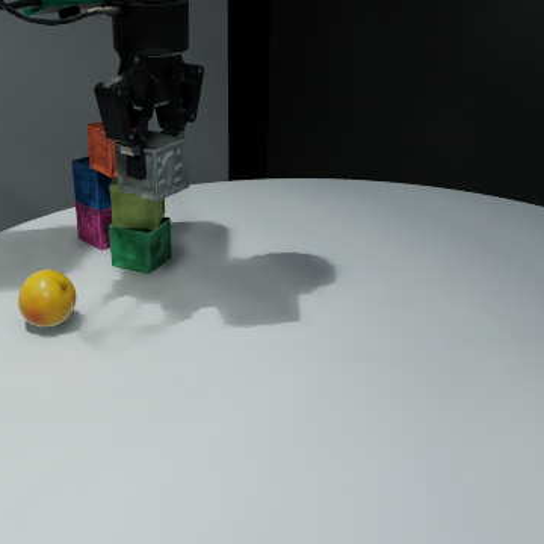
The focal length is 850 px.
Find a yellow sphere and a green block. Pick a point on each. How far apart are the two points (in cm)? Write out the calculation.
Yellow sphere: pixel (43, 299), depth ≈ 86.5 cm
Green block: pixel (147, 250), depth ≈ 99.8 cm
Offset in the image plane ≈ 11.4 cm
Depth offset = 99.8 - 86.5 = 13.3 cm
Straight-line distance = √(offset in the image plane² + depth offset²) = √(11.4² + 13.3²) = 17.5 cm
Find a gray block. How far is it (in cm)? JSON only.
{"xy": [168, 153], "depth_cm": 86.1}
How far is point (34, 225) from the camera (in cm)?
116.0
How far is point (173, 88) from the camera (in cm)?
85.0
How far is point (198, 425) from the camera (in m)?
0.734
